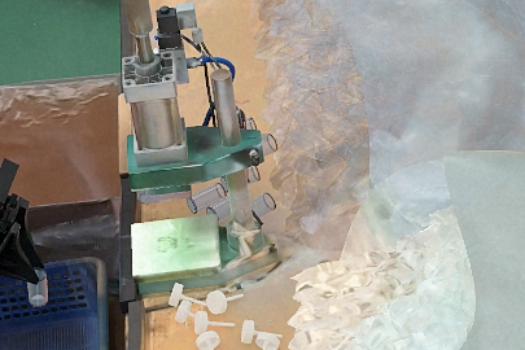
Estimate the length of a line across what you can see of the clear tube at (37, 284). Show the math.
True span ≈ 5.9 cm
Opposite edges: (37, 268), (37, 307)
Span in the image = 307 − 268 = 39 px
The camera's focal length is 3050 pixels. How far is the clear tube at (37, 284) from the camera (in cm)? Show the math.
Depth = focal length × true span ÷ span in the image = 3050 × 5.9 ÷ 39 = 461.4 cm
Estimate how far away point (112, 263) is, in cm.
491.0
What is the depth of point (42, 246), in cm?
489.0
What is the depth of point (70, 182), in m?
5.23
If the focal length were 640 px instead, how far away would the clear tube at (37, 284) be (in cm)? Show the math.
Depth = focal length × true span ÷ span in the image = 640 × 5.9 ÷ 39 = 96.8 cm
